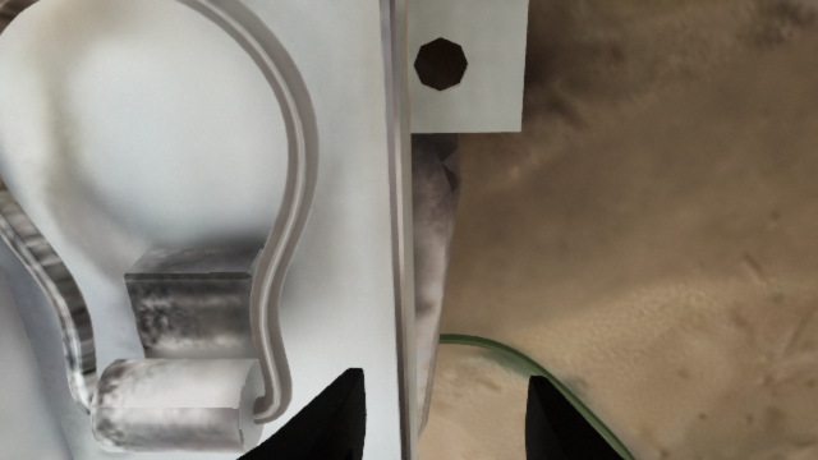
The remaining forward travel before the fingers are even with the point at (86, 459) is 2.4 centimeters.
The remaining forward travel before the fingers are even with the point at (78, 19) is 2.5 centimeters.
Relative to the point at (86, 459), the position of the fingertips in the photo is higher.
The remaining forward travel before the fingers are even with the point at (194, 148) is 2.6 centimeters.
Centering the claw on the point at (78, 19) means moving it 7.3 centimeters to the left and 6.6 centimeters up.
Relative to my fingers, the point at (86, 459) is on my left.
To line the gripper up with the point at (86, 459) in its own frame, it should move 10.0 centimeters to the left and 5.2 centimeters down.
